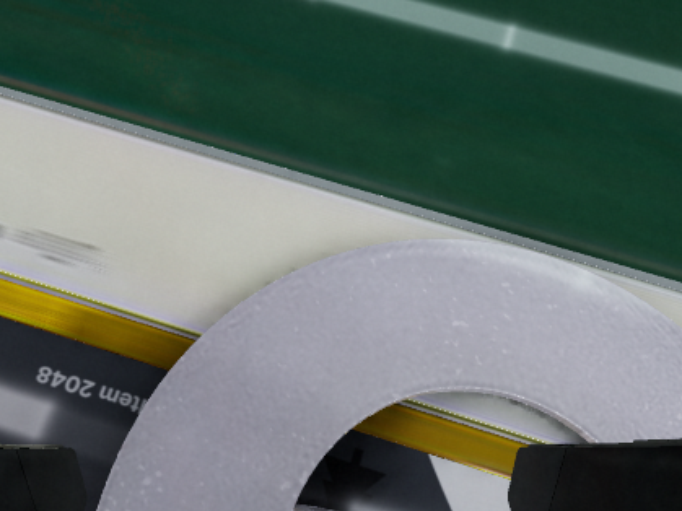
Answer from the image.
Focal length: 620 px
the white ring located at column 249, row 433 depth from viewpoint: 0.168m.
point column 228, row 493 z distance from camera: 0.162m.
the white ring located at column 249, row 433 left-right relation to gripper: Left.
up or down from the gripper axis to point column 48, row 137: Up.
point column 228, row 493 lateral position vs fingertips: Left: 0.020m.
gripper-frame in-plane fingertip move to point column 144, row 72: Left: 0.059m, up: 0.030m.
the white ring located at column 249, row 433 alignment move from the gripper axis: Left: 0.015m, down: 0.046m.
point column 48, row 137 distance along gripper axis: 0.138m.
